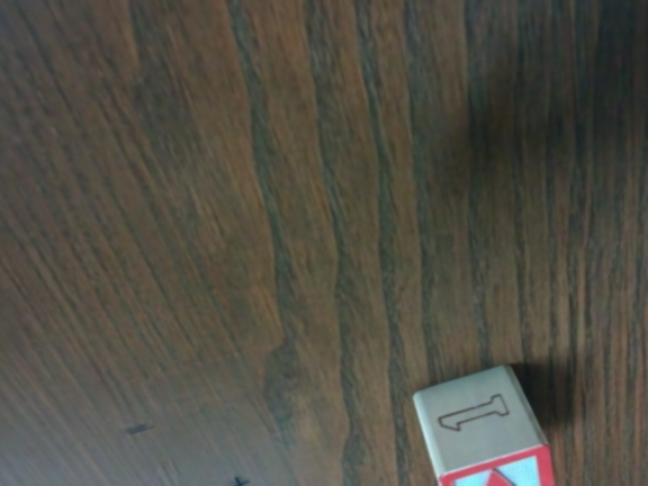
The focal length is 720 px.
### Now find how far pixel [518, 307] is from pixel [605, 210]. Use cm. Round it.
Roughly 4 centimeters.

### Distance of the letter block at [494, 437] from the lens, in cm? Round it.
Roughly 19 centimeters.

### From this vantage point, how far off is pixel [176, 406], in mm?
Roughly 199 millimeters.

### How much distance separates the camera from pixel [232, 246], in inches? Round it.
I'd estimate 7 inches.

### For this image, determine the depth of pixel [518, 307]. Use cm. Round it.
Maybe 20 centimeters.

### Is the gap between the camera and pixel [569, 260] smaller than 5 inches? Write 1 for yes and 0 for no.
0

